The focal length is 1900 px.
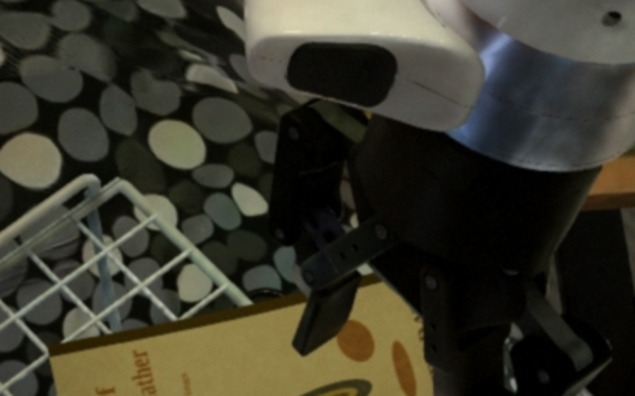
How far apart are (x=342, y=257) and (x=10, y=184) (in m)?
0.662

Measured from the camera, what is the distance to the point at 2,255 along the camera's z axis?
49.82 inches

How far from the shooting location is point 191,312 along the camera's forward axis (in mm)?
893

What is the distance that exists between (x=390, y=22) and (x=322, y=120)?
127mm

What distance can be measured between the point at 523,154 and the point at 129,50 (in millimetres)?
887

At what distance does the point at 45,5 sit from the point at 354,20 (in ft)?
2.952

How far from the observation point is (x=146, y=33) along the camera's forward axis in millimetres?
1437

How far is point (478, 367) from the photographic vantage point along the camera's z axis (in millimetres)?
660

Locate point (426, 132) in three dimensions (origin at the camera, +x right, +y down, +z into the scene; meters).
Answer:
(0.033, -0.020, 0.575)

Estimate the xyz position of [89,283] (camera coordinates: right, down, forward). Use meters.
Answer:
(-0.153, 0.057, 1.278)

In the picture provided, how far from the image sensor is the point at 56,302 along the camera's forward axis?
1.261m

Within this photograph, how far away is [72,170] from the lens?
1.309 metres

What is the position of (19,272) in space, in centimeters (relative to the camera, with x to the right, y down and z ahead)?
(-19.7, 4.9, 126.3)

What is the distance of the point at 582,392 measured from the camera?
56.34 inches

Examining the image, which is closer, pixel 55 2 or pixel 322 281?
pixel 322 281

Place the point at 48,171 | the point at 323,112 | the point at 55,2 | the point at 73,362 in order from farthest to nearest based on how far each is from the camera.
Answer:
the point at 55,2 > the point at 48,171 > the point at 73,362 > the point at 323,112

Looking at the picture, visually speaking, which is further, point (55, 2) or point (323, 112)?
point (55, 2)

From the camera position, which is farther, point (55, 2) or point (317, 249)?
point (55, 2)

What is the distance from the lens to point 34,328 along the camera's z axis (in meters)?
1.251

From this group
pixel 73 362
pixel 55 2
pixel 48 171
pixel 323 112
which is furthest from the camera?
pixel 55 2

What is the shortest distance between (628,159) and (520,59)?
88.2 centimetres

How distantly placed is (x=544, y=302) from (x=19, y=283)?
68.8 centimetres

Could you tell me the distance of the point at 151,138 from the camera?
137.2cm
